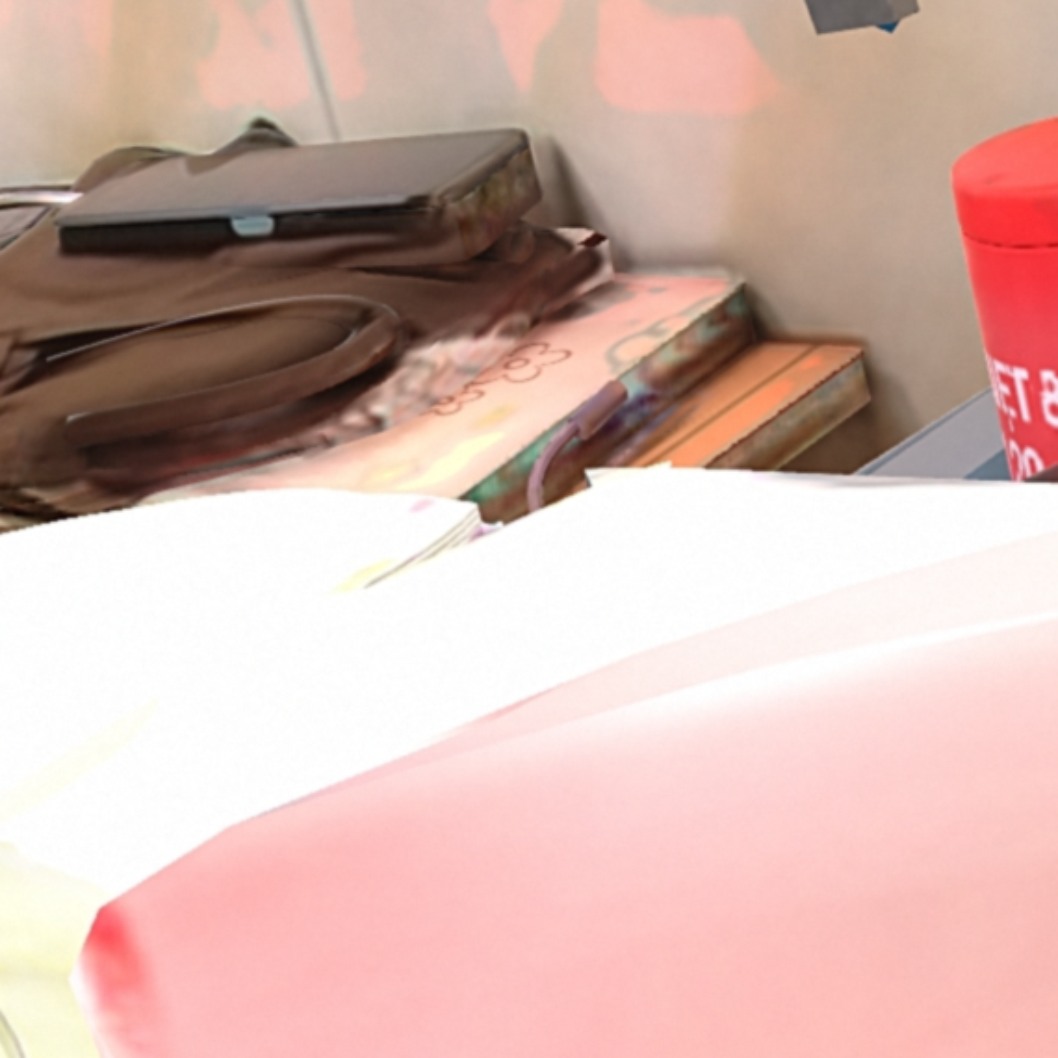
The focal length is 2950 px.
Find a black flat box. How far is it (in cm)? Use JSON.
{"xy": [340, 203], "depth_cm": 94.9}
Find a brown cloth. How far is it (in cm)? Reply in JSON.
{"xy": [84, 435], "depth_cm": 88.6}
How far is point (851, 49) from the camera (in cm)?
87.0
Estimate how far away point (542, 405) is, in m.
0.89
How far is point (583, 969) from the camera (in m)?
0.24
